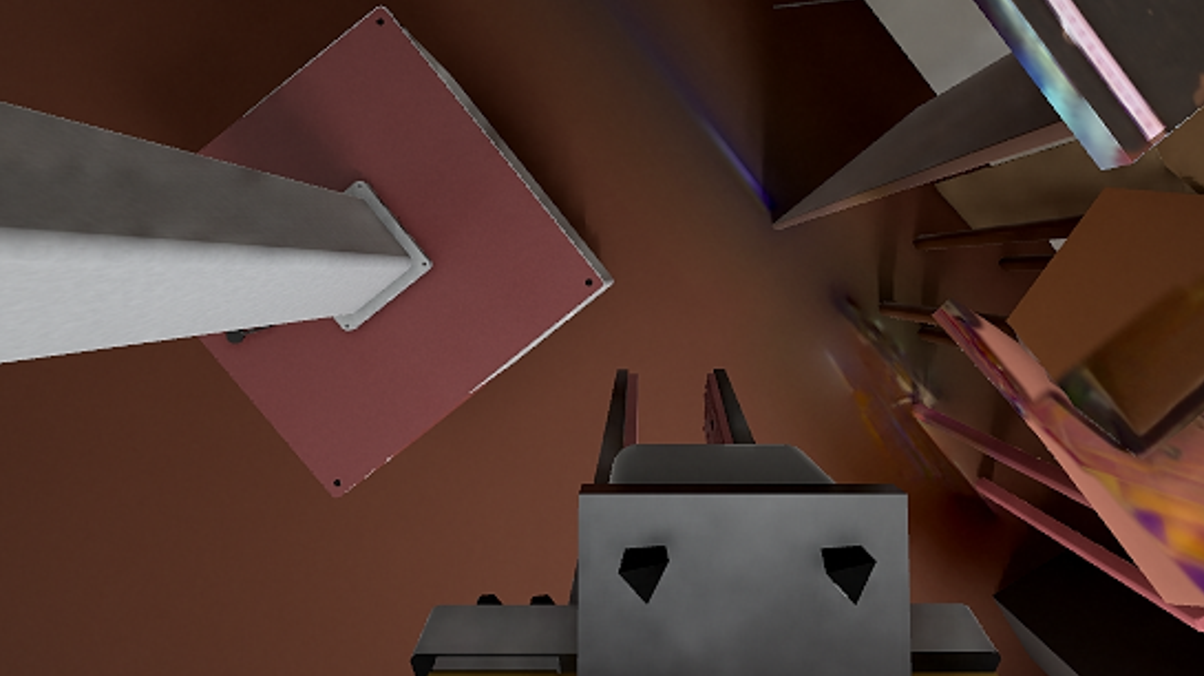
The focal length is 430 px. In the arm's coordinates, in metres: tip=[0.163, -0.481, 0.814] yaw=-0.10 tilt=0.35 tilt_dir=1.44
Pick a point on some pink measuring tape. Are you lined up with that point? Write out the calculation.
Pink measuring tape: pixel (1081, 34)
Going straight down, the gripper lands at: (644, 290)
Error right in the image ≈ 0.263 m
Error up in the image ≈ 0.187 m
Image right, in the arm's axes = (cos(yaw), sin(yaw)) = (cos(-0.10), sin(-0.10)) = (0.995, -0.100)
Image up, in the arm's axes = (-sin(yaw), cos(yaw)) = (0.100, 0.995)
Move = error right * image right + error up * image up = 0.263 * (0.995, -0.100) + 0.187 * (0.100, 0.995) = (0.280, 0.160) m
Goal = tip + move = (0.163, -0.481) + (0.280, 0.160) = (0.443, -0.321) m
Distance to move = sqrt(0.280^2 + 0.160^2) = 0.322 m
Lined up (within 0.02 m)? 0.322 >= 0.02, so no
